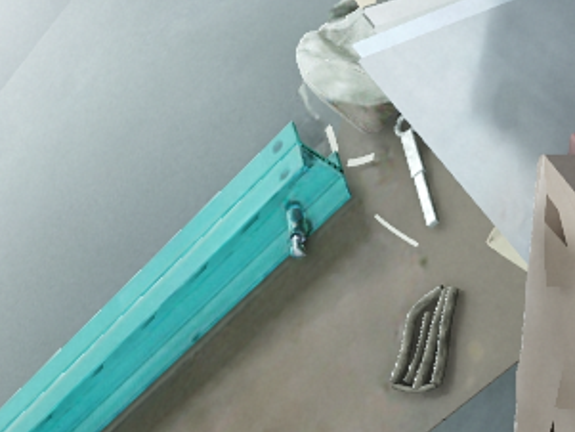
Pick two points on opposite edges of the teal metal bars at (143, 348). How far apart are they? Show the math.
True size ≈ 8.5 cm
Edge pixels: (118, 321), (165, 370)
Size in the image = √((165 − 118)² + (370 − 321)²) = 68 px
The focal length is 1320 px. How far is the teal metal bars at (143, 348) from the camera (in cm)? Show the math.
Depth = focal length × true size / size in the image = 1320 × 8.5 / 68 = 165.0 cm
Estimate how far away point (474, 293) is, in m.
1.26
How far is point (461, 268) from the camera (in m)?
1.29
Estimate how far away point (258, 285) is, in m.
1.56
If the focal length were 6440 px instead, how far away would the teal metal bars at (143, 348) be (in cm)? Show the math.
Depth = focal length × true size / size in the image = 6440 × 8.5 / 68 = 805.0 cm
